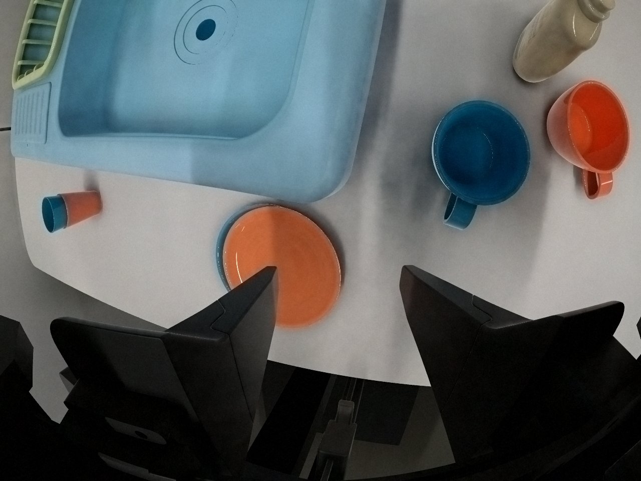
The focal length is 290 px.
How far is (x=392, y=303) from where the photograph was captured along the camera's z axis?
0.213m

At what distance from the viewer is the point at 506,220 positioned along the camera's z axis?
0.569 feet

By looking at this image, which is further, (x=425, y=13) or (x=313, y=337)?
(x=313, y=337)

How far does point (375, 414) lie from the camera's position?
0.827 meters

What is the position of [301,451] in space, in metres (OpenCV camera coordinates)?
(-0.027, 0.301, 0.330)

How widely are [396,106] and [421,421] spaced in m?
1.297

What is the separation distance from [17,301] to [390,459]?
165.7 centimetres

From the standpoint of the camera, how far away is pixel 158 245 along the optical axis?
0.861 ft

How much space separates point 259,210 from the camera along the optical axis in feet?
0.673

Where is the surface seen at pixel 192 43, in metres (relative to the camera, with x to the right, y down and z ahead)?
(-0.093, -0.143, 0.160)

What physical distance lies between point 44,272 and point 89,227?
411mm

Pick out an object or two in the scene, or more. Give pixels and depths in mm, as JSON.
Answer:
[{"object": "yellow dish rack", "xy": [53, 57], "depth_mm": 119}, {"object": "orange cup", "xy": [89, 203], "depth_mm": 255}, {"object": "soap bottle", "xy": [540, 56], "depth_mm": 104}, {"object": "blue cup", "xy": [57, 221], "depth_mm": 212}, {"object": "orange mug", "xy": [598, 115], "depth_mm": 118}, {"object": "blue mug", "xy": [476, 140], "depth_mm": 162}]

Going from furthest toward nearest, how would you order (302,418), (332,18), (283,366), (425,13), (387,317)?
1. (283,366)
2. (302,418)
3. (387,317)
4. (425,13)
5. (332,18)

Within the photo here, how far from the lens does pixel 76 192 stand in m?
0.244

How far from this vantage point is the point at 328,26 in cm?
8.5

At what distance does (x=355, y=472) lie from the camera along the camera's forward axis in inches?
49.50

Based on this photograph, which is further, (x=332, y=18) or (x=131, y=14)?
(x=131, y=14)

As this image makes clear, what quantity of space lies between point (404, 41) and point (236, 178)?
152 millimetres
